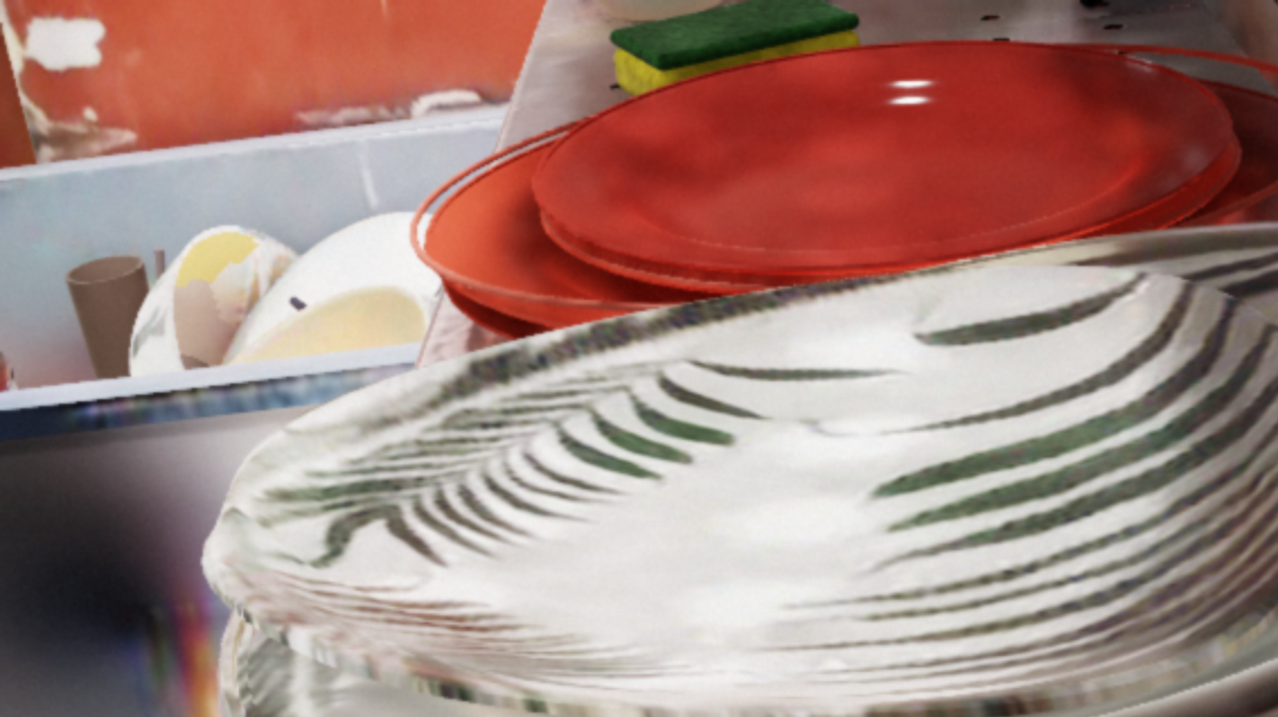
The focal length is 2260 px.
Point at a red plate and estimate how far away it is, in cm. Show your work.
Position in the image: (1042, 140)
Edge pixels: (534, 189), (1232, 125)
Span in pixels = √((1232 - 534)² + (189 - 125)²) = 701 px
Actual span ≈ 18.8 cm
Distance from the camera = focal length × actual span / span in pixels = 2260 × 18.8 / 701 = 60.6 cm
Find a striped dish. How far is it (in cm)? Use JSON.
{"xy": [596, 472], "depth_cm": 42.1}
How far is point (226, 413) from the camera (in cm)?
103.5
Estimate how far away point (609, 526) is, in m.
0.397
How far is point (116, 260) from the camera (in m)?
1.399
